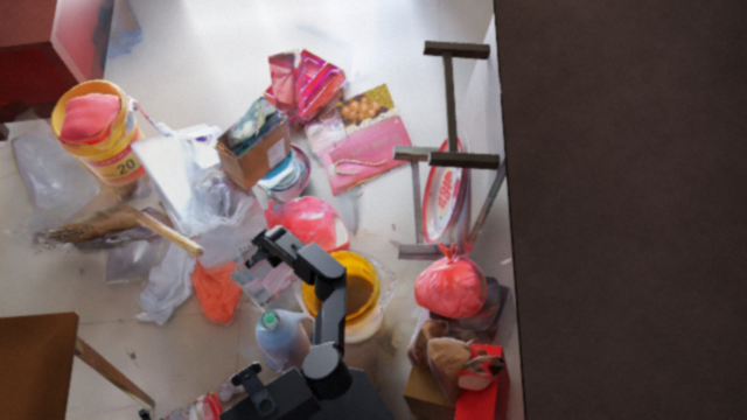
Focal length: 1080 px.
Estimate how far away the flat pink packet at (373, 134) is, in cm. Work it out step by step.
True span ≈ 34.8 cm
Endpoints: (322, 157), (402, 122)
Apparent span = √((402 - 322)² + (157 - 122)²) = 87 px
Depth = focal length × true span / apparent span = 1080 × 34.8 / 87 = 432.0 cm
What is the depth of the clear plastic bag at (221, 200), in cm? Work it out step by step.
True span ≈ 21.7 cm
Endpoints: (192, 208), (248, 194)
Apparent span = √((248 - 192)² + (208 - 194)²) = 58 px
Depth = focal length × true span / apparent span = 1080 × 21.7 / 58 = 404.1 cm
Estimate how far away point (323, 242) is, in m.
3.897
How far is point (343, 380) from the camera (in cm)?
313.8
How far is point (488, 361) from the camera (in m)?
3.420
